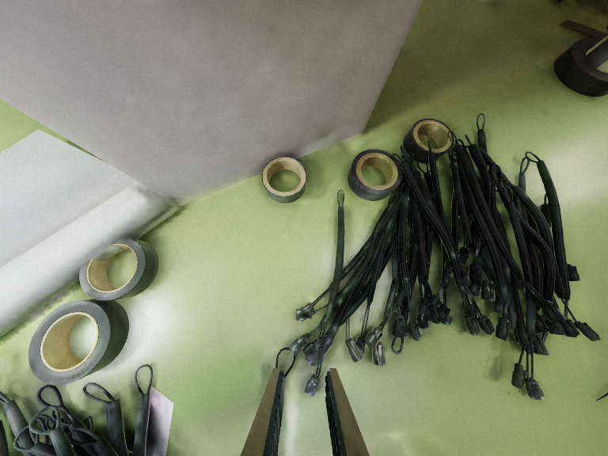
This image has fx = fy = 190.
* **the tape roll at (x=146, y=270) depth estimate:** 16.9 centimetres
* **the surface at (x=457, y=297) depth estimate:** 18.5 centimetres
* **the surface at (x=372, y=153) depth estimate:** 20.3 centimetres
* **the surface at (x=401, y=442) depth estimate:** 15.4 centimetres
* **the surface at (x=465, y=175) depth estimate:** 19.7 centimetres
